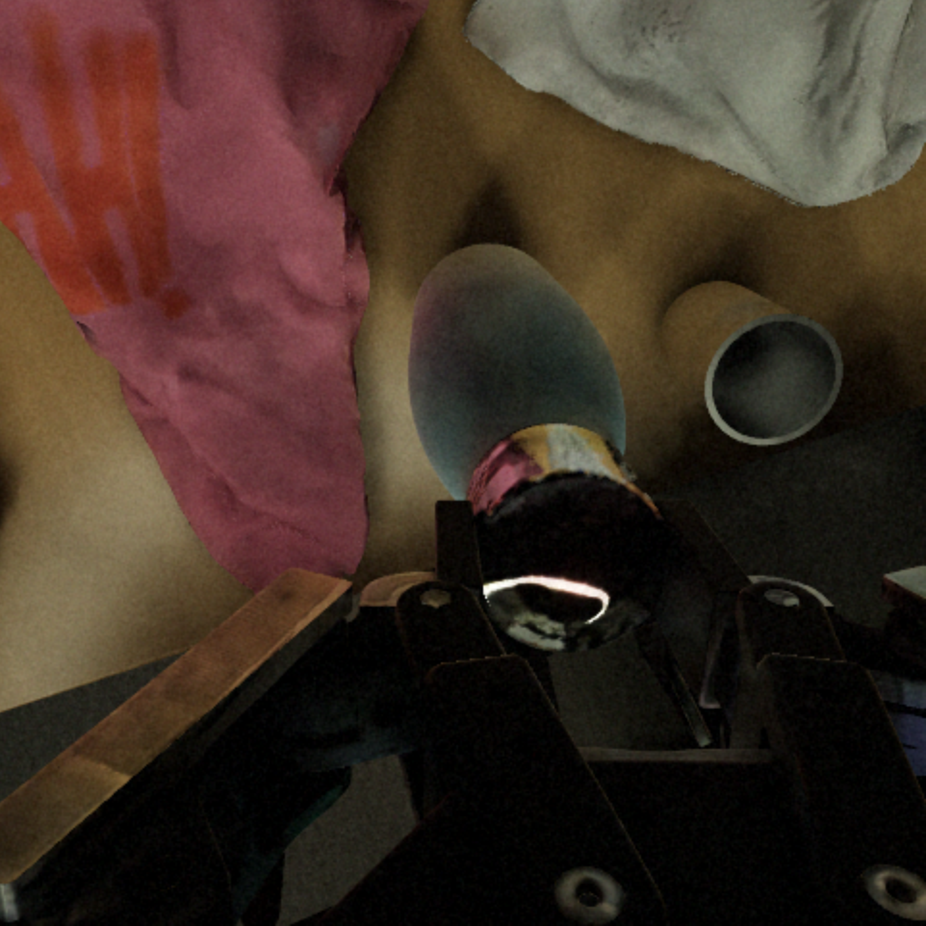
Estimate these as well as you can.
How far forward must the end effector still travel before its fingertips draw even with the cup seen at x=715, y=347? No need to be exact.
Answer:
0.20 m
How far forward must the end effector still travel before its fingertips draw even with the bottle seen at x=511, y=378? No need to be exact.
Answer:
0.05 m
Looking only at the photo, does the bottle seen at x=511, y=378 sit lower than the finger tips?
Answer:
no
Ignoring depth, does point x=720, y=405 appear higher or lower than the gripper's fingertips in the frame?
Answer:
higher
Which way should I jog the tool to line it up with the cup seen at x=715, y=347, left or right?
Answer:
right
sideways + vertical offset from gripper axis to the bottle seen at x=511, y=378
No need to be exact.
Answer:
left 0.01 m and up 0.02 m
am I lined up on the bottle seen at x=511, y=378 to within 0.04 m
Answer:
yes
